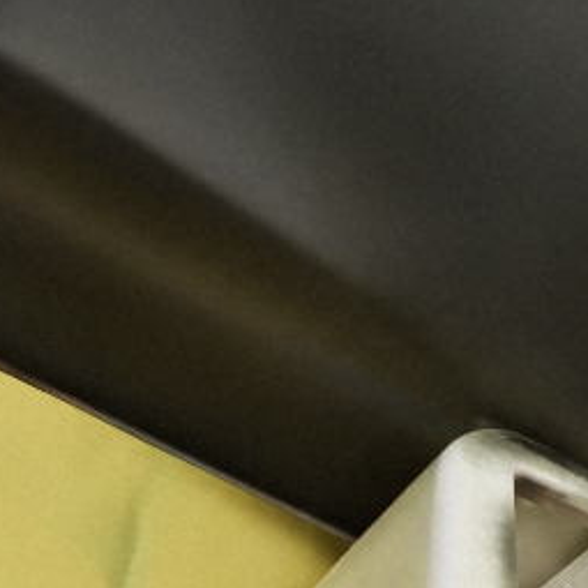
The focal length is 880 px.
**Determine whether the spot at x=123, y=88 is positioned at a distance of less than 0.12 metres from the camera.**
no

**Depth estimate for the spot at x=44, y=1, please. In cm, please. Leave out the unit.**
26.6

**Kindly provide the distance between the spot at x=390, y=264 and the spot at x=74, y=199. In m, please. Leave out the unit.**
0.124

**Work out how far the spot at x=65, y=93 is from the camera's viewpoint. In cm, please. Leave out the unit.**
27.6

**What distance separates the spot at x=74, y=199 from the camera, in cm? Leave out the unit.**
31.6

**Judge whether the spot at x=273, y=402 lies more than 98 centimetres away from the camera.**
no

